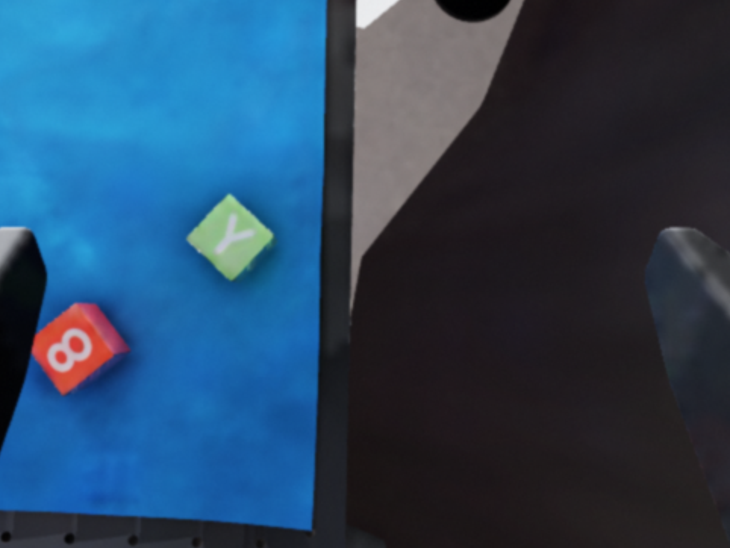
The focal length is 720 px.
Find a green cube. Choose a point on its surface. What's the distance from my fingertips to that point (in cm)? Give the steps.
Where the fingertips would meet: pixel (346, 255), depth ~ 10.2 cm
Green cube: pixel (230, 247), depth ~ 33.4 cm
Forward = object depth - fingertip depth = 33.4 - 10.2 = 23.2 cm
Right of the fingertips ~ -4.8 cm
Down from the fingertips ~ 2.4 cm
Total distance = sqrt(forward**2 + right**2 + down**2) = sqrt(23.2**2 + (-4.8)**2 + 2.4**2) = 23.8 cm
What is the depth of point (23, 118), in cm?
37.6
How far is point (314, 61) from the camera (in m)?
0.383
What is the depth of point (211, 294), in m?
0.359
